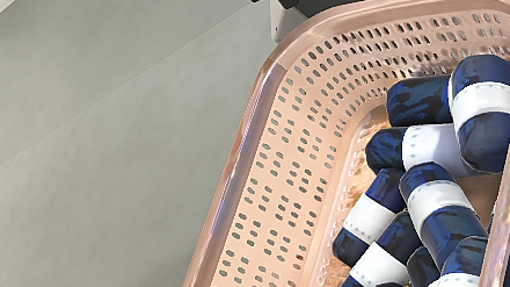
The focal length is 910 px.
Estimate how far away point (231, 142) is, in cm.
236.2
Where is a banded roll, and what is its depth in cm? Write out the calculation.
Pixel: (445, 219)
Endpoints: (415, 226), (465, 196)
Apparent span = sqrt((465 - 415)**2 + (226 - 196)**2) = 58 px
Actual span ~ 4.5 cm
Depth = focal length * actual span / apparent span = 910 * 4.5 / 58 = 70.6 cm
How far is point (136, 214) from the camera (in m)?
2.53
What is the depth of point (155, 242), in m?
2.39
